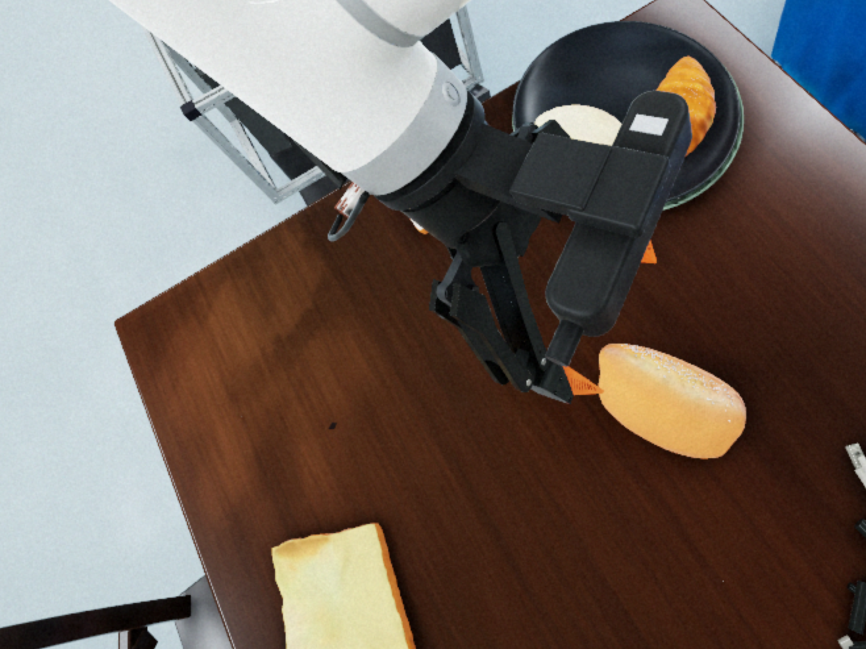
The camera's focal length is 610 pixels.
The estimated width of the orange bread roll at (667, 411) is 7.8 cm.
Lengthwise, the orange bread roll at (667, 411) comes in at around 13.3 cm.
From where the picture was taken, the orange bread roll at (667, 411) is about 52.4 cm away.
